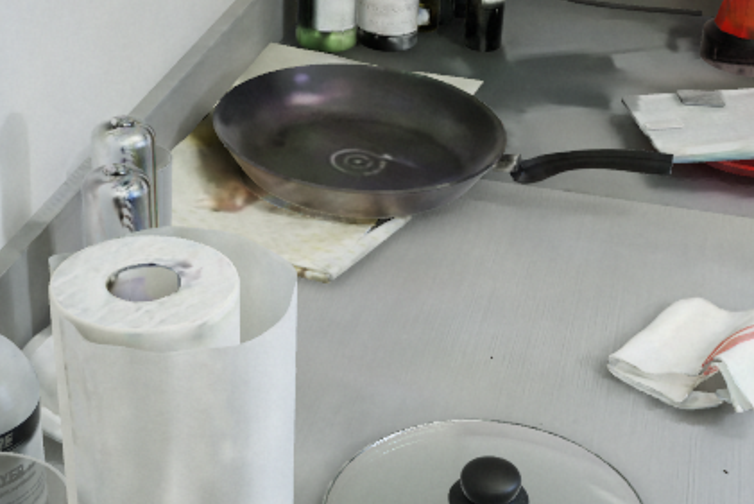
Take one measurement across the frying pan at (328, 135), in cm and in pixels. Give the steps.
Physical size ≈ 48.7 cm
Opposite edges: (214, 131), (673, 162)
Size in the image = √((673 - 214)² + (162 - 131)²) = 460 px
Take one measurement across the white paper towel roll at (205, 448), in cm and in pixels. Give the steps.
Physical size ≈ 13.3 cm
Opposite edges: (62, 448), (293, 448)
Size in the image = 293 - 62 = 231 px
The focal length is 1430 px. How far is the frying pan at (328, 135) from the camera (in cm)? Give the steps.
Distance = focal length × physical size / size in the image = 1430 × 48.7 / 460 = 151.4 cm
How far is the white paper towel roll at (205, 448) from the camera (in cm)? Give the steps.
Distance = focal length × physical size / size in the image = 1430 × 13.3 / 231 = 82.3 cm
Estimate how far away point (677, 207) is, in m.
1.560
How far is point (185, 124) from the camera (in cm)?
153.5
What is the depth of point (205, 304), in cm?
79.5
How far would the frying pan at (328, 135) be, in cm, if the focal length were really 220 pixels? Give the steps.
Distance = focal length × physical size / size in the image = 220 × 48.7 / 460 = 23.3 cm
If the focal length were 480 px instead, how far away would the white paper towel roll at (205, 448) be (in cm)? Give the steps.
Distance = focal length × physical size / size in the image = 480 × 13.3 / 231 = 27.6 cm
